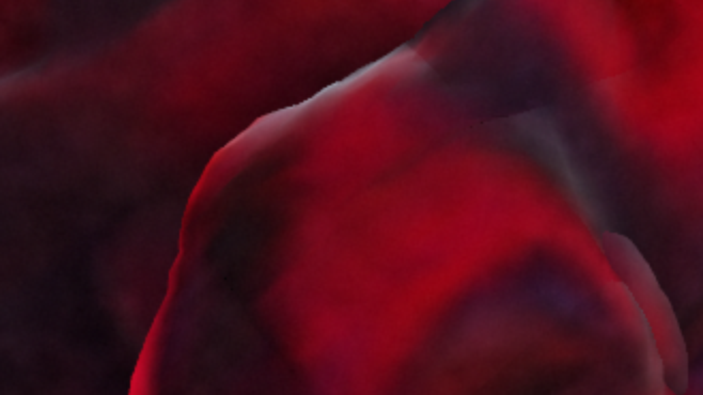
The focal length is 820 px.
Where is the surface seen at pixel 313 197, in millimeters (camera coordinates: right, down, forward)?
(-7, 0, 159)

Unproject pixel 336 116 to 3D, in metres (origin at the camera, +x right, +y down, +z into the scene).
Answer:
(-0.003, -0.016, 0.169)

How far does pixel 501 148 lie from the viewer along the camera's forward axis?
159mm

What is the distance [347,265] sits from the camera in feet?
0.503

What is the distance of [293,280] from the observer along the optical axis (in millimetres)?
156

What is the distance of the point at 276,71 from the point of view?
0.702ft

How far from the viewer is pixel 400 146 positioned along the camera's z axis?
0.161m

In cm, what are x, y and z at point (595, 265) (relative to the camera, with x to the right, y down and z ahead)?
(4.7, 1.3, 15.4)

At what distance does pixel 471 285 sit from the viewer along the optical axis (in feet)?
0.492

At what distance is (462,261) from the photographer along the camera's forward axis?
150mm

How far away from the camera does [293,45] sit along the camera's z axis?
21.3 cm

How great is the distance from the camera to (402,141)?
0.162m
